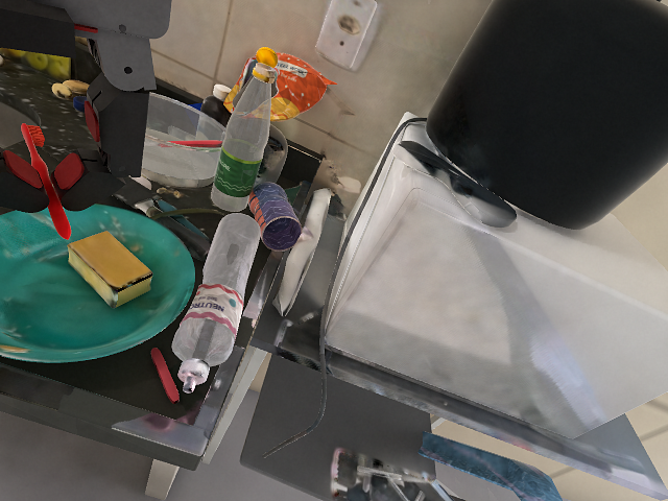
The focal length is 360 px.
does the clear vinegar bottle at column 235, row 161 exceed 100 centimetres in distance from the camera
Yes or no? no
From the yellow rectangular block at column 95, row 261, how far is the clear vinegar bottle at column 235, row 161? roughly 24.0 centimetres
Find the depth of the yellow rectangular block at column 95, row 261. That's 39.4 centimetres.
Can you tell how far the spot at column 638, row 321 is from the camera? That's 43.2 centimetres.
